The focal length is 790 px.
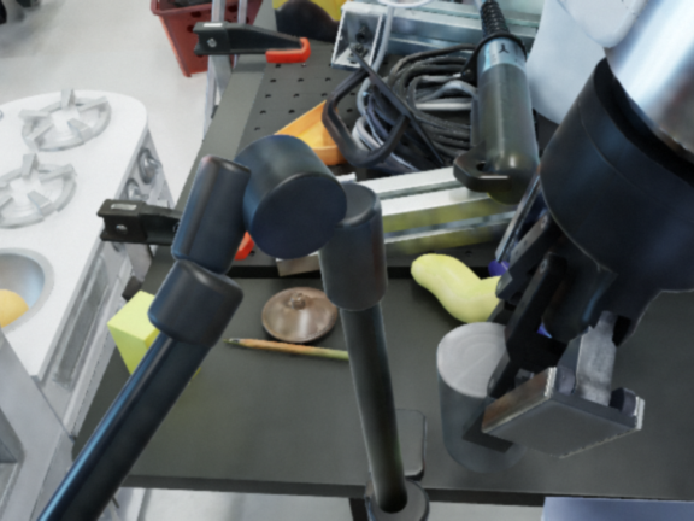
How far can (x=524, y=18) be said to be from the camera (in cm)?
68.5

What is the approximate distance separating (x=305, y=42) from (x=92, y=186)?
49.2 cm

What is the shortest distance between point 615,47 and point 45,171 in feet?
3.466

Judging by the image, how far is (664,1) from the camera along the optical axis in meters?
0.206

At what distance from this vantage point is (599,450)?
17.14 inches

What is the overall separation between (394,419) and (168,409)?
130mm

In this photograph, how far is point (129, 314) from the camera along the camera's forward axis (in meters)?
0.465

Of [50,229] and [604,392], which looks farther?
[50,229]

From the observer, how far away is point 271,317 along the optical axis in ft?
1.703

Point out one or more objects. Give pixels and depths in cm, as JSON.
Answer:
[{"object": "brown round lid", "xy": [280, 314], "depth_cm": 51.7}, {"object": "black cylindrical handle", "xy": [506, 181], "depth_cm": 47.9}]

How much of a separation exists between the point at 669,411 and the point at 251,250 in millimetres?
293

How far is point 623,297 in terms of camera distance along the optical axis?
0.848ft

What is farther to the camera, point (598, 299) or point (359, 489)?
point (359, 489)

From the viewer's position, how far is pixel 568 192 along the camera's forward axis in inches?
10.05

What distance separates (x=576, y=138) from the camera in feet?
0.823

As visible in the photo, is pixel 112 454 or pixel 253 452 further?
pixel 253 452

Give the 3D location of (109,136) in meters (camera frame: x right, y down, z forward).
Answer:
(-0.356, -0.185, 1.202)

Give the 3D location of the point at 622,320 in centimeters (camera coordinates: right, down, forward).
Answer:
(9.5, 2.1, 27.1)
